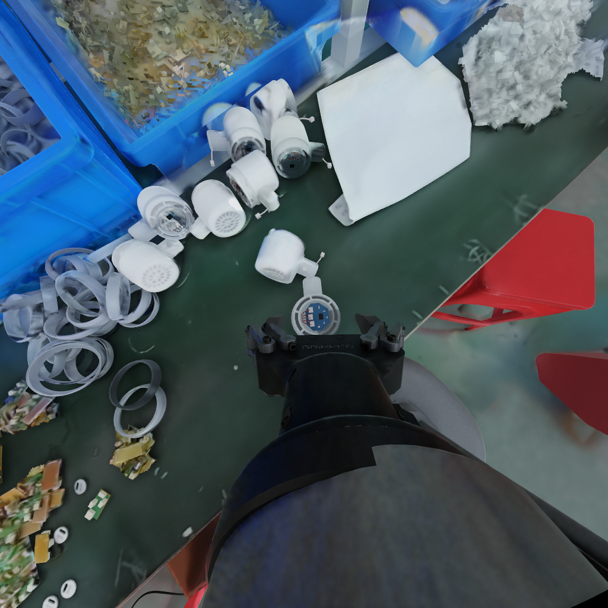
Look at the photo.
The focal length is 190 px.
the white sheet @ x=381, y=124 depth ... 32.9 centimeters.
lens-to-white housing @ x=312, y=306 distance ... 22.8 centimeters.
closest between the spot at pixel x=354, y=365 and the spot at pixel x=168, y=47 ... The spot at pixel x=354, y=365.
